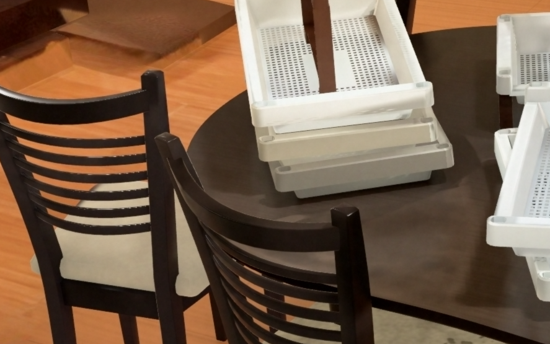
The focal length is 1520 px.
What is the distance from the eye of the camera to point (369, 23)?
9.613 feet

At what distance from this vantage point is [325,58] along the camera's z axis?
259.0 cm

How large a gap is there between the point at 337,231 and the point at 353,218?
36 mm

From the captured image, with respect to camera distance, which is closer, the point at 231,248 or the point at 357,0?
the point at 231,248

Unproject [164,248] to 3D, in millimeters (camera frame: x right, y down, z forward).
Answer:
(-210, 145, 2899)

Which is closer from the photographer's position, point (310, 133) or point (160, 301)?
point (310, 133)

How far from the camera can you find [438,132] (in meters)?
2.612

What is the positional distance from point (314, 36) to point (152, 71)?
1.083ft

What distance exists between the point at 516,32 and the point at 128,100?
768 millimetres

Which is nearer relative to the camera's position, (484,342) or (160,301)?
(484,342)

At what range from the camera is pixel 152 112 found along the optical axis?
2726mm

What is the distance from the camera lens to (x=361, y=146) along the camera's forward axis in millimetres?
2563

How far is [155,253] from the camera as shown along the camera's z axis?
2916mm

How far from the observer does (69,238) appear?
313.7cm

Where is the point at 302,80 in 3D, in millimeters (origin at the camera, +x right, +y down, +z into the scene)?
(50, -164, 2740)

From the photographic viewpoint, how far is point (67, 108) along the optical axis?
2.724 metres

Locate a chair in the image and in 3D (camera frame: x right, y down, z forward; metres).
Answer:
[127,266], at (-0.293, 0.187, 3.021)

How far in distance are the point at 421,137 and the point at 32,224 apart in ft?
2.845
